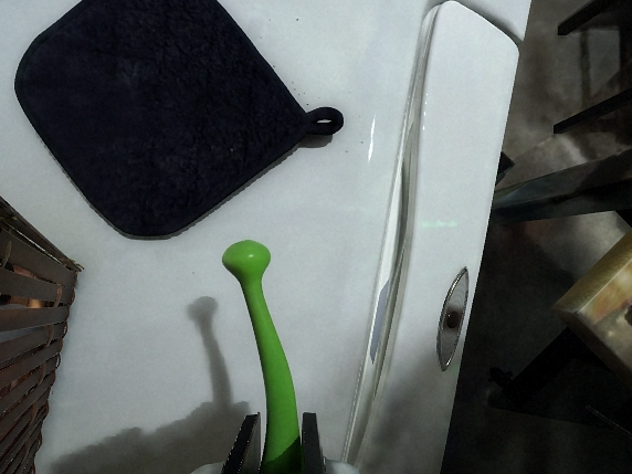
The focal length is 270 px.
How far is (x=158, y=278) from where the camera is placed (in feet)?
0.632

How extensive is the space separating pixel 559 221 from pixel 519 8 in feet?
3.915

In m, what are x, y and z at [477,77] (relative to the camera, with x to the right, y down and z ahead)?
(0.142, -0.140, 0.259)

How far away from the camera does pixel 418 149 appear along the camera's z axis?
0.227m

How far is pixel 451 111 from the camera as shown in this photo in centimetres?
24.2

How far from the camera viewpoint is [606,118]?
3.943 ft

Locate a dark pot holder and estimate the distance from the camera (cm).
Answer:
(180, 84), 18.5 cm

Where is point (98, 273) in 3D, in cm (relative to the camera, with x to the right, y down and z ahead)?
(-16.6, 2.9, 19.0)

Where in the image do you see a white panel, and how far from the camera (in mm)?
(430, 346), 244 mm

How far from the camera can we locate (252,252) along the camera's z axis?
0.331 feet

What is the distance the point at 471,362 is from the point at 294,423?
1285 mm

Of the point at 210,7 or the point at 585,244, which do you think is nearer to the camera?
the point at 210,7

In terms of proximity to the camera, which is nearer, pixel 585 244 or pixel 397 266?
pixel 397 266

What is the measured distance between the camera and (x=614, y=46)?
1.220m

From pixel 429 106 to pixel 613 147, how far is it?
1497 millimetres

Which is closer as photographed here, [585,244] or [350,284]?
[350,284]

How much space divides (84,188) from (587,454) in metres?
1.853

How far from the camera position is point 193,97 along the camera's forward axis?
185 mm

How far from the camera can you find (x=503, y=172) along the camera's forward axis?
1.020 metres
